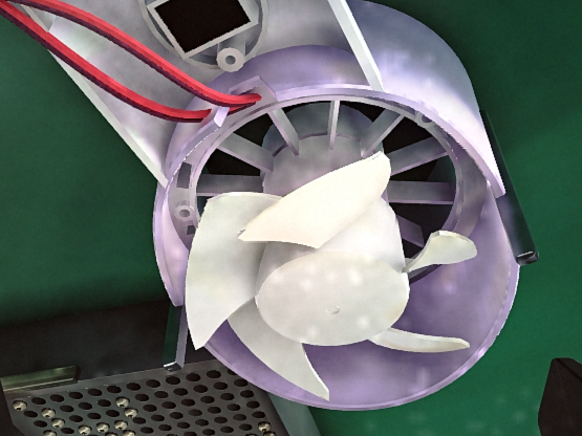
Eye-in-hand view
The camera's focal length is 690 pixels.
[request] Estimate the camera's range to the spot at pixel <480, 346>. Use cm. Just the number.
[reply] 12.4
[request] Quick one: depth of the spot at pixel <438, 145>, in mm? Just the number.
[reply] 127
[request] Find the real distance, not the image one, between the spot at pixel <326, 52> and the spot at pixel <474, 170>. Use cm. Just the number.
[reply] 3.6
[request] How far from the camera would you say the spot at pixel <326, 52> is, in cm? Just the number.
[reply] 11.0
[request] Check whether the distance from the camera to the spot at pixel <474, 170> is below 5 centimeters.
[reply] No
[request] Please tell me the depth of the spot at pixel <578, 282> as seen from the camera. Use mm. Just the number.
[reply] 181
